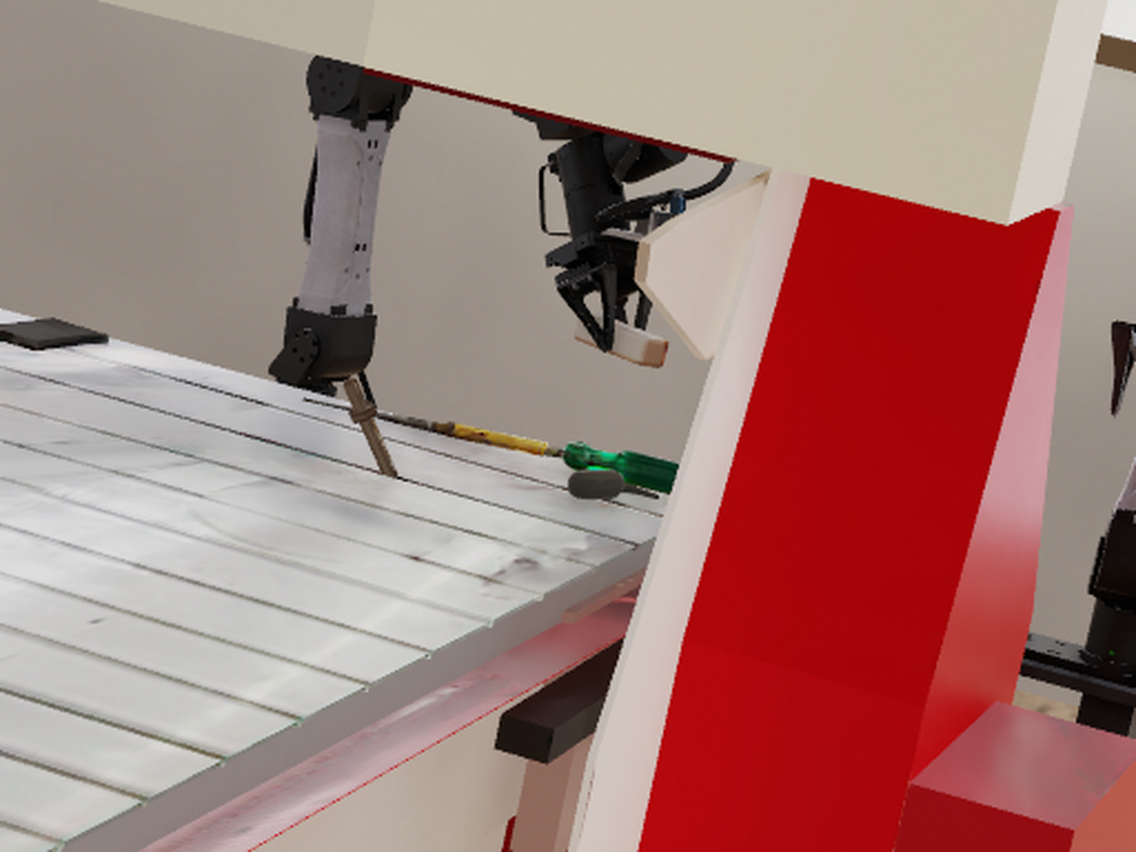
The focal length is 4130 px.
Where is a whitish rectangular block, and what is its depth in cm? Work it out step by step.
Position in the image: (648, 353)
Edges: (615, 337), (665, 357)
Span in the image = √((665 − 615)² + (357 − 337)²) = 54 px
Physical span ≈ 5.0 cm
Depth = focal length × physical span / span in the image = 4130 × 5.0 / 54 = 382.4 cm
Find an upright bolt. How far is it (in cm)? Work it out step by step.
Position in the image: (376, 442)
Edges: (351, 377), (383, 474)
Span in the image = √((383 − 351)² + (474 − 377)²) = 102 px
Physical span ≈ 8.9 cm
Depth = focal length × physical span / span in the image = 4130 × 8.9 / 102 = 360.4 cm
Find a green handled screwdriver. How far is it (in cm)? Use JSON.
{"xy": [640, 469], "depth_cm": 356.5}
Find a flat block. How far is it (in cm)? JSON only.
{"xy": [25, 331], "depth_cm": 367.0}
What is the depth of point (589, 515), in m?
3.458
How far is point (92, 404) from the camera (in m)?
3.492
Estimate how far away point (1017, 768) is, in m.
3.276
